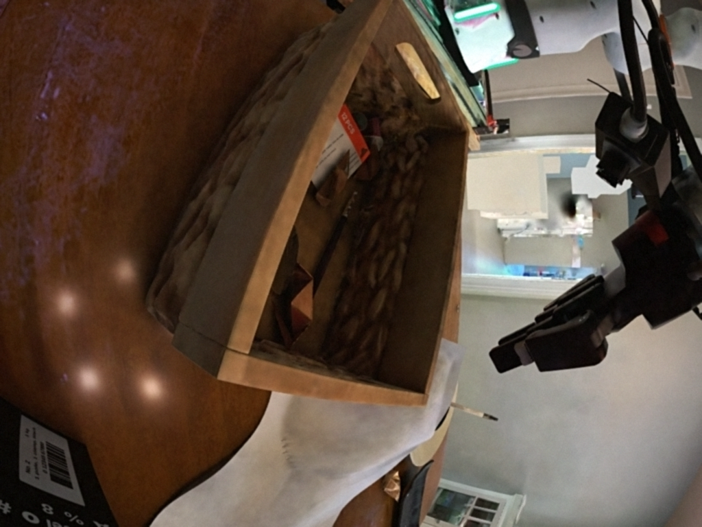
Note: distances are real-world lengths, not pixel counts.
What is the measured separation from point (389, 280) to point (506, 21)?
483 mm

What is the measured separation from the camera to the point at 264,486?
9.34 inches

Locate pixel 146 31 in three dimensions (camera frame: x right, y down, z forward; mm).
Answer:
(-144, -163, 145)

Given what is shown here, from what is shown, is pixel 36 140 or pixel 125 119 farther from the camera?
pixel 125 119

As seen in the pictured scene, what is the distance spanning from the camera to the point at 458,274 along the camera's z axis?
64.3 centimetres

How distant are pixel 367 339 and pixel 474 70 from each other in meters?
0.527

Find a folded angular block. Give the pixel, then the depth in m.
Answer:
[304, 296], 0.243 m

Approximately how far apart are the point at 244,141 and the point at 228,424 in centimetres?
20.9

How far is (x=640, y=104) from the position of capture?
62 mm

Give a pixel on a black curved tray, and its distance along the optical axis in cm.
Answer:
(414,501), 51.1 cm

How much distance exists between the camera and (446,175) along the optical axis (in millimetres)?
308

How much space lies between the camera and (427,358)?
240 mm

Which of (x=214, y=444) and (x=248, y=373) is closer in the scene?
(x=248, y=373)

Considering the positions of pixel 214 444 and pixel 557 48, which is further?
pixel 557 48

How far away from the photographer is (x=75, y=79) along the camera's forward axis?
11.5cm

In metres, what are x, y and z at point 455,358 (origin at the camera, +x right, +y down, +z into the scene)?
(0.122, 0.110, 0.341)

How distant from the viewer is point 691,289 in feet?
0.344

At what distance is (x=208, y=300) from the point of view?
112mm

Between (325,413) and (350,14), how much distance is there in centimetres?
34.2
